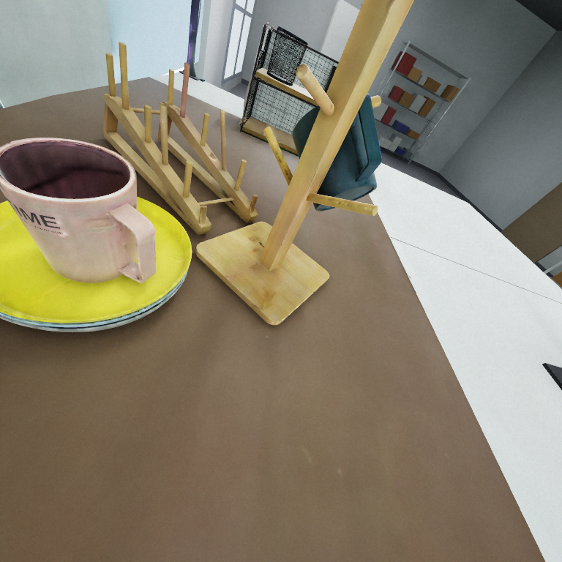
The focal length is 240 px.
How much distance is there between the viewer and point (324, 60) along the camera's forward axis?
742 millimetres

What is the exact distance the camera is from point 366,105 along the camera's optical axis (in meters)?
0.227

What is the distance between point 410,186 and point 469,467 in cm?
112.7

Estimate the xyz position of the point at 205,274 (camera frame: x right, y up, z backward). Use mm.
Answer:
(-100, 8, -315)

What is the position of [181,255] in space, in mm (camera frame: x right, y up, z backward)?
(-119, 31, -283)

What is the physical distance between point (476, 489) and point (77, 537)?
356mm

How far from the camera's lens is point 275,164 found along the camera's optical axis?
2.207ft

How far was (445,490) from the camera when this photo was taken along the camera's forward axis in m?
0.240

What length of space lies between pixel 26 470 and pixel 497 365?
60.7cm

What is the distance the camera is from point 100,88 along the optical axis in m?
0.590

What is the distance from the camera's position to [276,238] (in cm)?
31.4

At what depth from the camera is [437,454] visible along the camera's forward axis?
0.263 m

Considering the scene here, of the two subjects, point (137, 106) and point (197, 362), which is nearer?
point (197, 362)

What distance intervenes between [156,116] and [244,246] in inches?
19.71

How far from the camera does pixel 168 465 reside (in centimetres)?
17.9

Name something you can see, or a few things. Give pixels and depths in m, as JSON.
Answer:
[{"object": "wooden plate rack", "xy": [198, 221], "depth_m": 0.344}, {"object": "pink mug", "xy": [41, 177], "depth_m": 0.198}, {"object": "black pen holder", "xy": [279, 78], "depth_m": 0.675}, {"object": "wooden mug rack", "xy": [283, 278], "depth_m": 0.348}]

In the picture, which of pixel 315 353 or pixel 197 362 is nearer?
pixel 197 362
